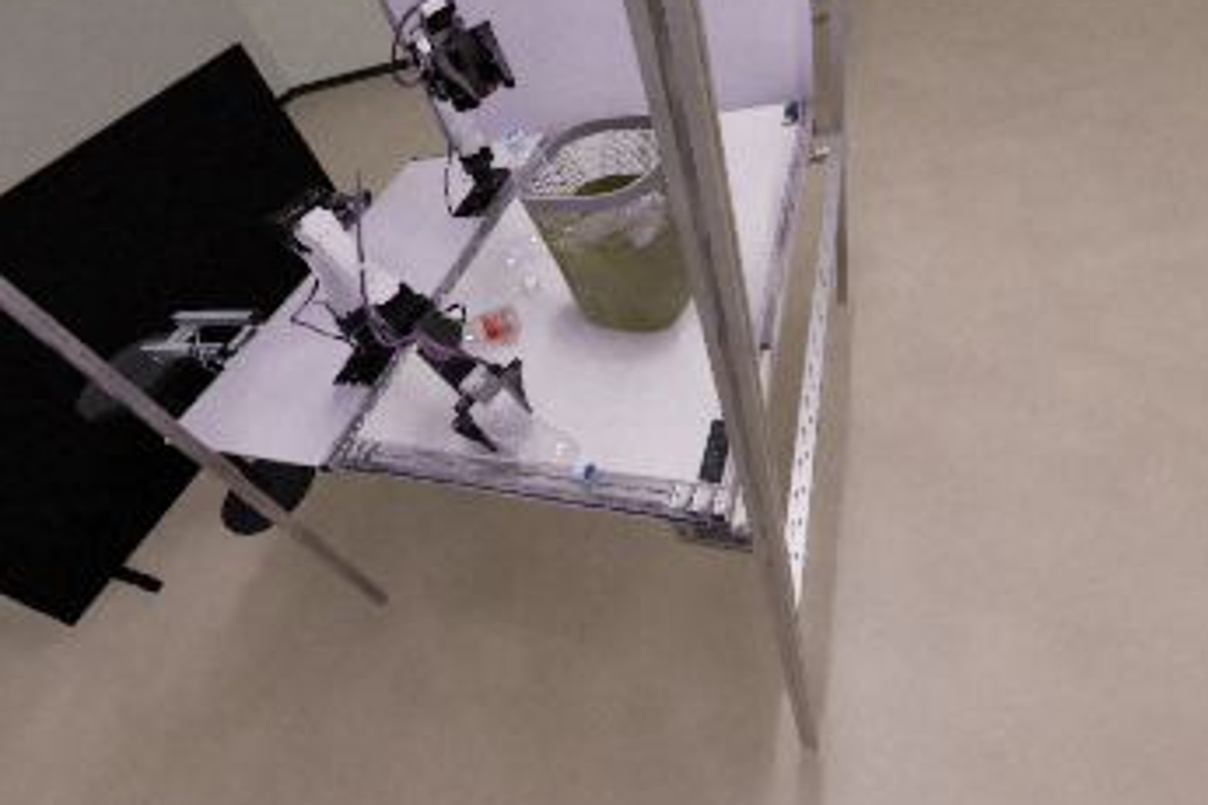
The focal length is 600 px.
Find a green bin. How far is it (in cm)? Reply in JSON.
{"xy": [628, 306], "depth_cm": 104.7}
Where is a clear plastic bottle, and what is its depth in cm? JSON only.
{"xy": [551, 449], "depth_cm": 89.6}
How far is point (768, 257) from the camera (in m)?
1.13
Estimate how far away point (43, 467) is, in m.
1.95
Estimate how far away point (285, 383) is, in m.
1.36
